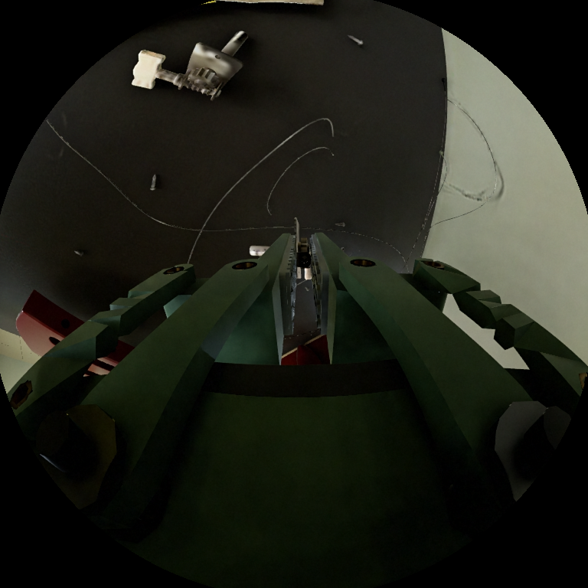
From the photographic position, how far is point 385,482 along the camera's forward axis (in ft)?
0.04

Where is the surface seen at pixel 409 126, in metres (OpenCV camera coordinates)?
(0.092, -0.132, 0.110)

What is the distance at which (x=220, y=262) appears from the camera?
0.17 m

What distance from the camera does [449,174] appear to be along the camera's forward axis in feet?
0.51

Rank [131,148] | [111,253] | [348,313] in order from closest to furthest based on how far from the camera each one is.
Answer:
1. [348,313]
2. [131,148]
3. [111,253]

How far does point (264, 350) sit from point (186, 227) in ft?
0.39

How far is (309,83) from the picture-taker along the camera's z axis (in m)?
0.07

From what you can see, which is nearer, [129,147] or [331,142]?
[129,147]

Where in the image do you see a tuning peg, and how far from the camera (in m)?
[217,69], 0.043 m

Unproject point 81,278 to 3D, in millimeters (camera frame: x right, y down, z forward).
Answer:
(-172, -13, 107)

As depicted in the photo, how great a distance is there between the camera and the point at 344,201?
0.17 meters

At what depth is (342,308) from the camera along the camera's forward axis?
0.04m

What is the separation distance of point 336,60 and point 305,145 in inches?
2.41

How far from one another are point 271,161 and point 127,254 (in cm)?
12.1

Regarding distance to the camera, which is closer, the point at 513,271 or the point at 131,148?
the point at 131,148

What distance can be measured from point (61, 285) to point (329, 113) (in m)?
0.24

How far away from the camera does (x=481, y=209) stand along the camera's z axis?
140mm

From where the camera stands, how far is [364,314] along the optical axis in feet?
0.15
